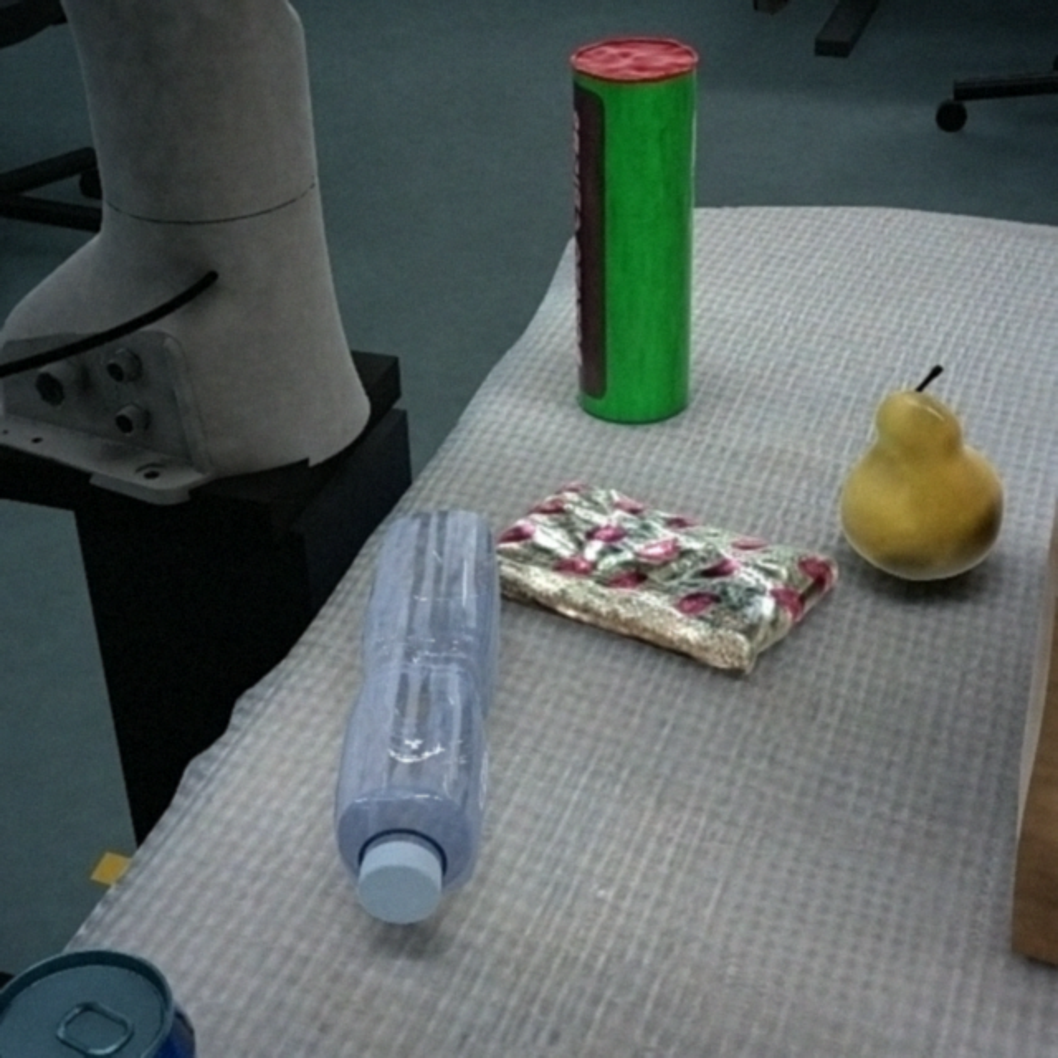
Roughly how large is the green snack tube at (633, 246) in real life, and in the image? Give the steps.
True span ≈ 21.1 cm
Edge pixels: (633, 38), (633, 424)
Span in pixels = 424 − 38 = 386 px
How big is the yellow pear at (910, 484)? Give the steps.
True span ≈ 8.5 cm
Edge pixels: (876, 417), (956, 573)
Span in pixels = √((956 − 876)² + (573 − 417)²) = 175 px
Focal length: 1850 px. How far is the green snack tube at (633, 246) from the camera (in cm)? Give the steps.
Depth = focal length × true span ÷ span in pixels = 1850 × 21.1 ÷ 386 = 101.1 cm
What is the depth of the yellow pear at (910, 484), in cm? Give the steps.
Depth = focal length × true span ÷ span in pixels = 1850 × 8.5 ÷ 175 = 89.9 cm
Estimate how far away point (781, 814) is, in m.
0.77
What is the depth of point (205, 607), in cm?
101.4
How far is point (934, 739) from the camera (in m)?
0.80
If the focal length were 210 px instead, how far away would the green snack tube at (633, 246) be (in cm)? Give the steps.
Depth = focal length × true span ÷ span in pixels = 210 × 21.1 ÷ 386 = 11.5 cm
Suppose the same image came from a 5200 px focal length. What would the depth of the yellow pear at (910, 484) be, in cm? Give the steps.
Depth = focal length × true span ÷ span in pixels = 5200 × 8.5 ÷ 175 = 252.6 cm
